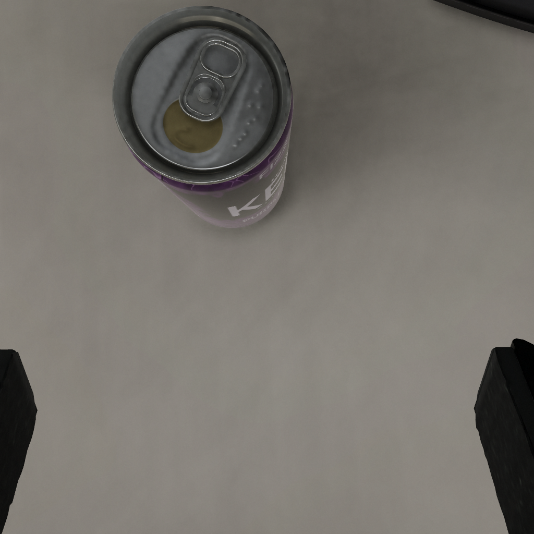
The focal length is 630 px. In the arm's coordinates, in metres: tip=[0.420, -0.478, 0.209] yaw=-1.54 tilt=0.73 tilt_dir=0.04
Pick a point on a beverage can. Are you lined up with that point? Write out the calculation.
Beverage can: at (201, 81)
Spot straight below the gripper: (265, 318)
Error right in the picture: about -0.017 m
Error up in the picture: about 0.083 m
Picture right, in the arm's axes = (cos(yaw), sin(yaw)) = (cos(-1.54), sin(-1.54)) = (0.031, -1.000)
Picture up, in the arm's axes = (-sin(yaw), cos(yaw)) = (1.000, 0.031)
Move = error right * picture right + error up * picture up = -0.017 * (0.031, -1.000) + 0.083 * (1.000, 0.031) = (0.082, 0.020) m
Goal = tip + move = (0.420, -0.478) + (0.082, 0.020) = (0.502, -0.458) m
Distance to move = sqrt(0.082^2 + 0.020^2) = 0.084 m
Lined up (within 0.02 m)? 0.084 >= 0.02, so no
